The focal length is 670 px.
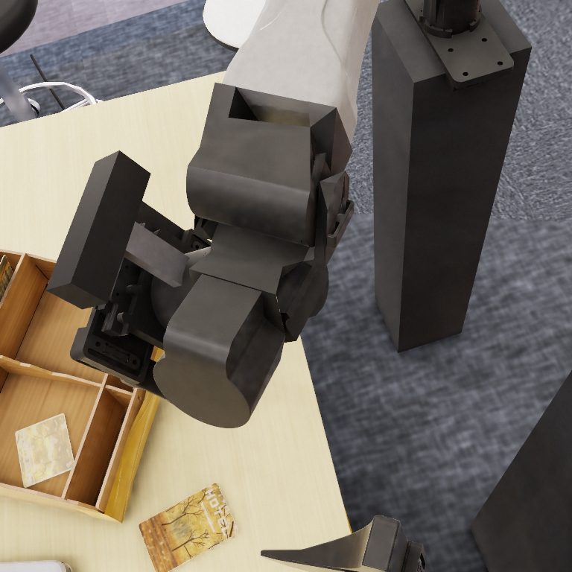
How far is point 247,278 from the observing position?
35.0 cm

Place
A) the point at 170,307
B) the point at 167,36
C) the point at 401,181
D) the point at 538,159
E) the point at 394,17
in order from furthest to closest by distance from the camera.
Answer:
the point at 167,36
the point at 538,159
the point at 401,181
the point at 394,17
the point at 170,307

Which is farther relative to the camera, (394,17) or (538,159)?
(538,159)

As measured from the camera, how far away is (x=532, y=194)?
1553 mm

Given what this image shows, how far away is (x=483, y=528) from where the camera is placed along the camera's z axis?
1110 mm

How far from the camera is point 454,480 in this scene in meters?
1.26

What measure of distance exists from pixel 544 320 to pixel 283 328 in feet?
3.83

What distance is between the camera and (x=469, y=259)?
1141 mm

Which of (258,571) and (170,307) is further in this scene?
(258,571)

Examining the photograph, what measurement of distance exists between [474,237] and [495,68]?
39.2cm

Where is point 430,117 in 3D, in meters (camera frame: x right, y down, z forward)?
(0.172, -0.202, 0.805)

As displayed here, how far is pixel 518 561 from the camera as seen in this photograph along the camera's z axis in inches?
37.64

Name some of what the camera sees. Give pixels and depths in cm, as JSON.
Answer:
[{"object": "yellow-brown card", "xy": [164, 543], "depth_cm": 55.2}, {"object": "pale patterned card", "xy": [48, 445], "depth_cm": 54.7}]

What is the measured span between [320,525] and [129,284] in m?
0.26

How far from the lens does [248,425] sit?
1.952ft

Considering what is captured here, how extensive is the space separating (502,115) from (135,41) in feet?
4.71

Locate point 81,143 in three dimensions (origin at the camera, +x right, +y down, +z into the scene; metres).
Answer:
(-0.239, -0.166, 0.786)

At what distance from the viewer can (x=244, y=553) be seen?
1.782ft
